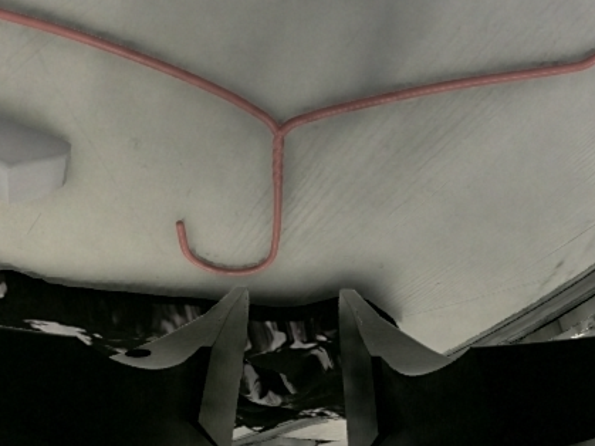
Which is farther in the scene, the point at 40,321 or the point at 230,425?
the point at 40,321

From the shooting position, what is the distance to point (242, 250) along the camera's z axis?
0.716 feet

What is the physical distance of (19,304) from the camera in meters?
0.225

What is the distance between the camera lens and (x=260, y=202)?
190 millimetres

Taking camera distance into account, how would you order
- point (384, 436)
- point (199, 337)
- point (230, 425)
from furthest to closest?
point (230, 425)
point (199, 337)
point (384, 436)

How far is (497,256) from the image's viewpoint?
22.5 cm

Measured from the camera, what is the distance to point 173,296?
25.6 cm

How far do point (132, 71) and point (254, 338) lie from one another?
0.515ft

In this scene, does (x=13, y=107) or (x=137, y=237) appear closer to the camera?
(x=13, y=107)

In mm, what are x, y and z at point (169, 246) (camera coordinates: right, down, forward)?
(-73, 13, 215)

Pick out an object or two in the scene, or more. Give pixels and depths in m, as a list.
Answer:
- pink hanger [310, 115]: 0.148 m

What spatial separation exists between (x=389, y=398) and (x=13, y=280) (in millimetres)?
270

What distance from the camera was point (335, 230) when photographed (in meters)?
0.206

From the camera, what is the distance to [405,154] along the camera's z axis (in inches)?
6.58

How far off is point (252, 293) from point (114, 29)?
18.0 cm

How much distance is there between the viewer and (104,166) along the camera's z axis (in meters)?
0.169

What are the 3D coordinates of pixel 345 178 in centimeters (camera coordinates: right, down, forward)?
(2.2, -2.0, 17.8)

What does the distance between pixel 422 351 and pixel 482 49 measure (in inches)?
4.42
